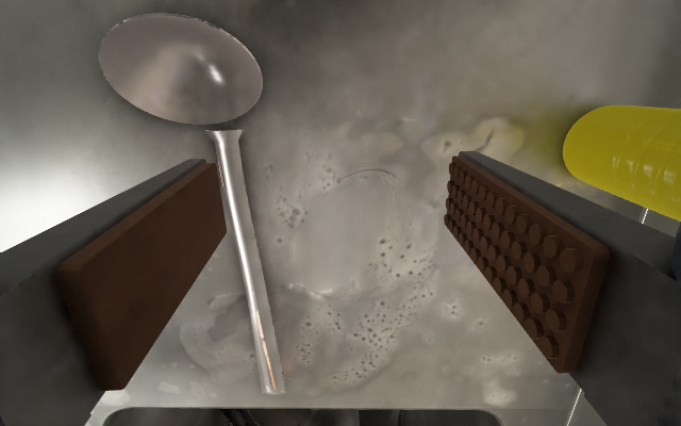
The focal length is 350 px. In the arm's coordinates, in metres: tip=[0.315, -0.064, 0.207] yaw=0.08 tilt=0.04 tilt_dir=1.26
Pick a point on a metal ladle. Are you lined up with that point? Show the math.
Metal ladle: pixel (199, 68)
Spot straight below the gripper: (329, 128)
Offset right in the picture ≈ -0.084 m
Offset up in the picture ≈ 0.042 m
Picture right, in the arm's axes = (cos(yaw), sin(yaw)) = (cos(0.08), sin(0.08)) = (0.997, 0.080)
Picture up, in the arm's axes = (-sin(yaw), cos(yaw)) = (-0.080, 0.997)
Move = offset right × picture right + offset up × picture up = -0.084 × (0.997, 0.080) + 0.042 × (-0.080, 0.997) = (-0.087, 0.035) m
New position = tip + move = (0.315, -0.064) + (-0.087, 0.035) = (0.228, -0.029) m
Length of the move = √((-0.087)² + 0.035²) = 0.094 m
Lined up (within 0.02 m)? 0.094 ≥ 0.02, so no
